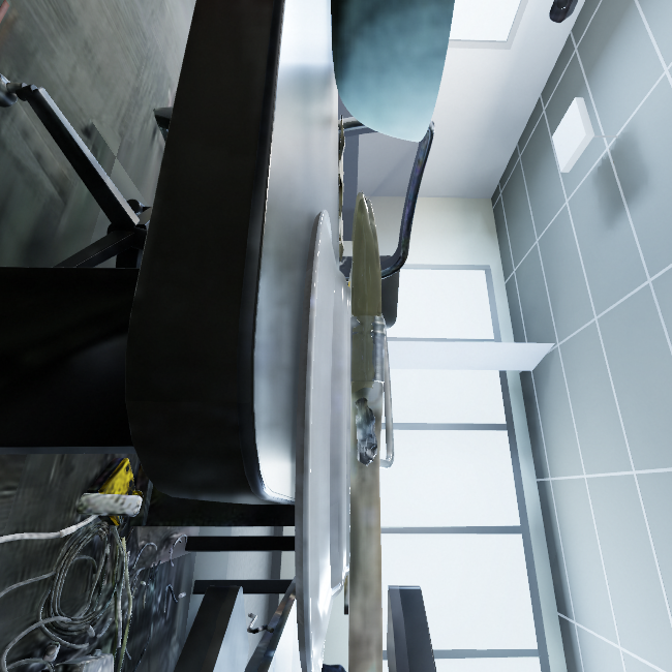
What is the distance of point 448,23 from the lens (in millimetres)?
214

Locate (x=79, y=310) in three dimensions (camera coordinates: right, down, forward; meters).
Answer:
(-0.348, -0.033, 0.544)

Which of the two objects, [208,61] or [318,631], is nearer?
[208,61]

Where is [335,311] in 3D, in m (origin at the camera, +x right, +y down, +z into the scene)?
(0.000, -0.008, 0.133)

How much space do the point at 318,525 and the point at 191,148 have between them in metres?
0.091

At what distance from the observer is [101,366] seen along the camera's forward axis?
49.5 centimetres

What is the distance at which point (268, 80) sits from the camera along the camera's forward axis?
2.67 inches

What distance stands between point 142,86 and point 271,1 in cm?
167.3

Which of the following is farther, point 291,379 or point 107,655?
point 107,655

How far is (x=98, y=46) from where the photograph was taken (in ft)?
3.793

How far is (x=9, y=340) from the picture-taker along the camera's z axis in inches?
20.38

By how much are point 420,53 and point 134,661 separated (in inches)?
73.06

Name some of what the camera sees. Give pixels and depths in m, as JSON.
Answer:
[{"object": "white plate", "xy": [328, 334], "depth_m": 0.120}]

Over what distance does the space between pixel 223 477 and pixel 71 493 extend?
1.256 metres

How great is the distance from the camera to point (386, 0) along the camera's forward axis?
0.215 meters

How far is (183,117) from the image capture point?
2.58 inches

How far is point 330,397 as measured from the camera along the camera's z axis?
11.6 cm

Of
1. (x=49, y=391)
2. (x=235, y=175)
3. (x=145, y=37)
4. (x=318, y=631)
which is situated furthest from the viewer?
(x=145, y=37)
